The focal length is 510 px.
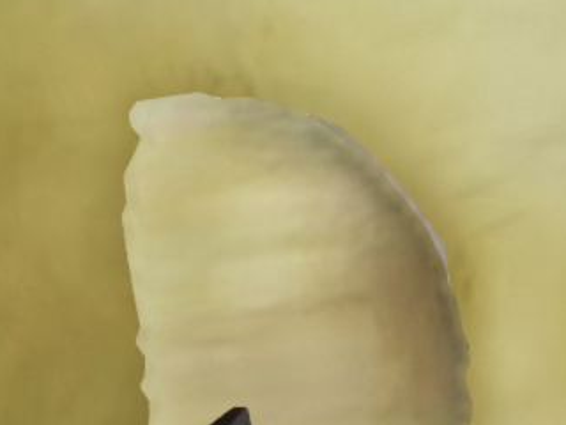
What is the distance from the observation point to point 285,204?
160 millimetres

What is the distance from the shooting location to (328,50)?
162mm

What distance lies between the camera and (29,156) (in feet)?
0.642

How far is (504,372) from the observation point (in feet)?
0.548

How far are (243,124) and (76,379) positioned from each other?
12.0 centimetres

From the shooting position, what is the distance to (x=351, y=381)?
0.163 meters

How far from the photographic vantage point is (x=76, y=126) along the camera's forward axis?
19.5 centimetres

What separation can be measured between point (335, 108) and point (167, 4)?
6.1cm

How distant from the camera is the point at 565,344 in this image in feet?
0.538

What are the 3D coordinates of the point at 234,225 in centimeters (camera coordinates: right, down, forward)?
(-1.3, 0.4, 16.5)

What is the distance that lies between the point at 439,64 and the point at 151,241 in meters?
0.107

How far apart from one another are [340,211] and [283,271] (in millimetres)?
26

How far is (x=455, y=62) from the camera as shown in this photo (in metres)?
0.152

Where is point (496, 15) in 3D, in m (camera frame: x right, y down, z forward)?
(0.068, -0.063, 0.152)

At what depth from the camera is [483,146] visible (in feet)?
0.545

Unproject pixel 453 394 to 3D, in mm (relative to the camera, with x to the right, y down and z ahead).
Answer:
(55, 58, 155)
